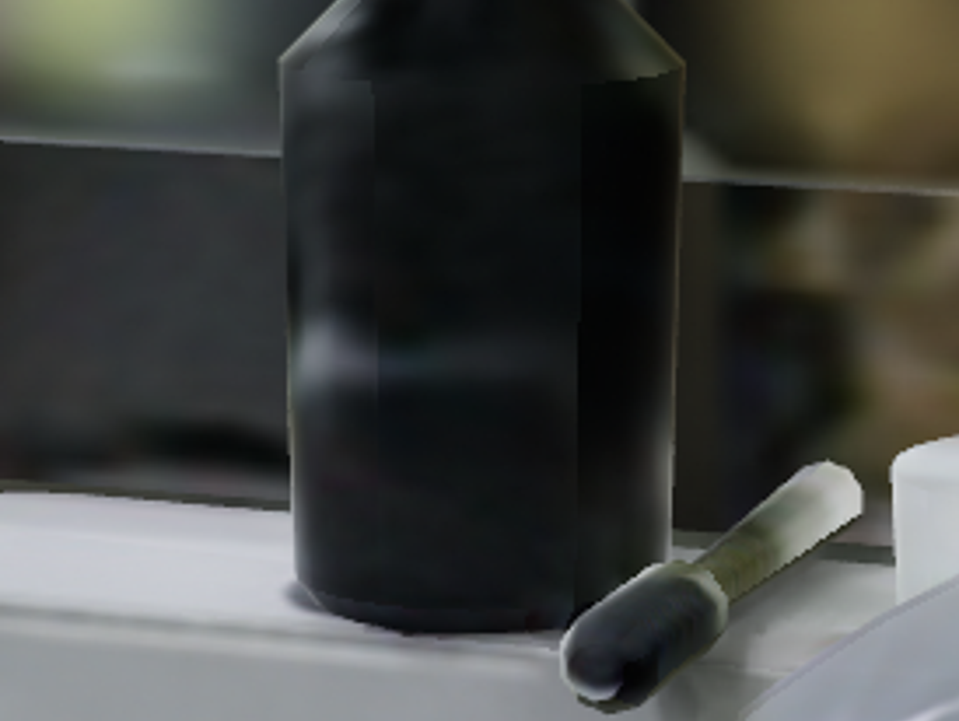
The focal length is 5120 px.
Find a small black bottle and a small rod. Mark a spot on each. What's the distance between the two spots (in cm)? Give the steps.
Small black bottle: at (418, 250), depth ≈ 52.3 cm
Small rod: at (824, 505), depth ≈ 56.7 cm
Difference across the image ≈ 4.8 cm
Depth difference = 56.7 − 52.3 = 4.4 cm
Total distance = √(difference across the image² + depth difference²) = √(4.8² + 4.4²) = 6.5 cm
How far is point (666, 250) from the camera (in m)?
0.539
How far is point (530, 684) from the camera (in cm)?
53.0
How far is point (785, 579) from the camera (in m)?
0.561
